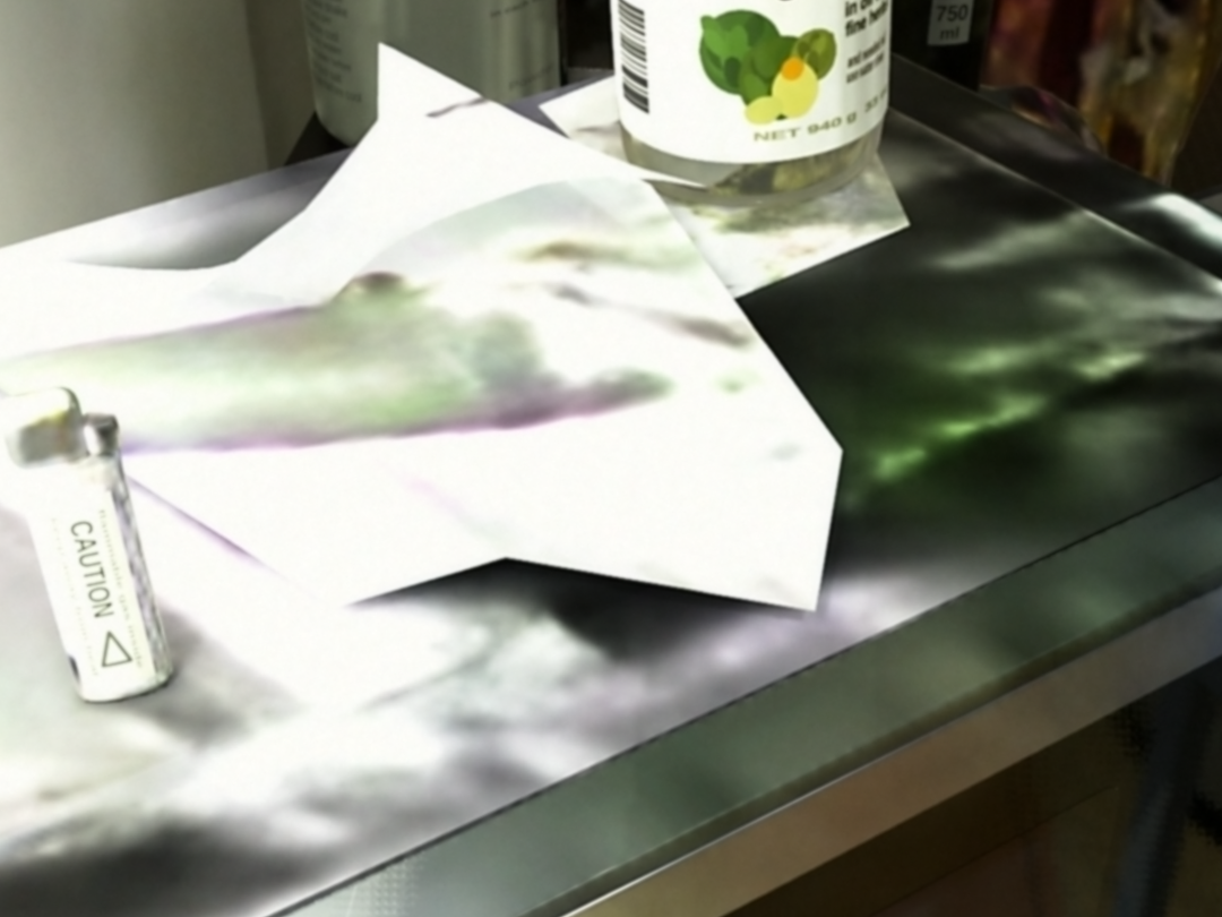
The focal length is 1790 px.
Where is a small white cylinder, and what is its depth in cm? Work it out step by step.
Position in the image: (91, 568)
Edges: (38, 555), (139, 526)
Span in the image = sqrt((139 - 38)**2 + (555 - 526)**2) = 105 px
Actual span ~ 2.3 cm
Depth = focal length * actual span / span in the image = 1790 * 2.3 / 105 = 39.2 cm
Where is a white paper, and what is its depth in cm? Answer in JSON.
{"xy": [519, 344], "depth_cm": 54.1}
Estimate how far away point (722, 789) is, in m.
0.396
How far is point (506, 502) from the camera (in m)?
0.474
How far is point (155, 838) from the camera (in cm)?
39.1
